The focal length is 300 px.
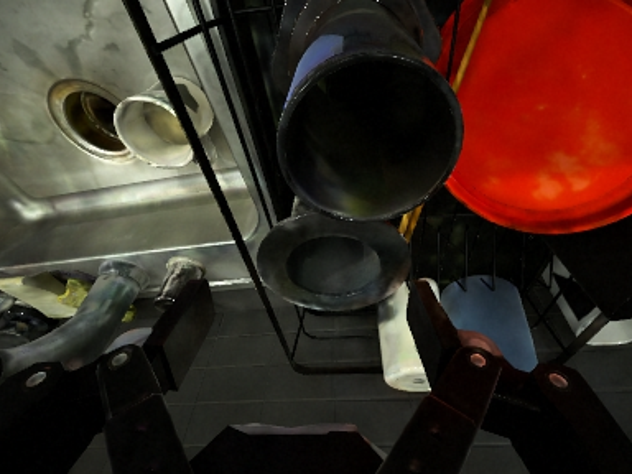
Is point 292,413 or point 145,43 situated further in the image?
point 292,413

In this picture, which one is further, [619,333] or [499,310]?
[619,333]

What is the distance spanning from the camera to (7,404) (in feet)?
0.249

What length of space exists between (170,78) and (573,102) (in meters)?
0.209

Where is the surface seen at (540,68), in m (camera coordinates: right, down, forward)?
(0.126, -0.095, 0.161)

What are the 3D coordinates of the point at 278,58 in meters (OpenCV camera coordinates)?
(-0.022, -0.112, 0.188)

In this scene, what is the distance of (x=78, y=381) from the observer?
0.087 m

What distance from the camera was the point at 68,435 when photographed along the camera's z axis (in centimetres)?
8.6

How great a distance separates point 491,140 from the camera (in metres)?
0.205

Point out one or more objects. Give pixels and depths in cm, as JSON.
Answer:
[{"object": "dark cylindrical container", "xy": [351, 150], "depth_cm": 16.5}, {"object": "black dish rack", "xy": [160, 71], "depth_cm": 13.7}]

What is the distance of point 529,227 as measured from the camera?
0.679 ft

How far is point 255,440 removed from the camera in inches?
2.69

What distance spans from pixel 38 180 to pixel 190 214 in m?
0.268

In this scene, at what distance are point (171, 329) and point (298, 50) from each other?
0.537 feet

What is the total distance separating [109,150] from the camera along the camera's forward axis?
18.52 inches

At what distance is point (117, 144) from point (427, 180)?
1.722ft

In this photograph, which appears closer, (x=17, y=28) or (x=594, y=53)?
(x=594, y=53)

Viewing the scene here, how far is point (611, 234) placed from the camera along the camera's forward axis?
179 millimetres
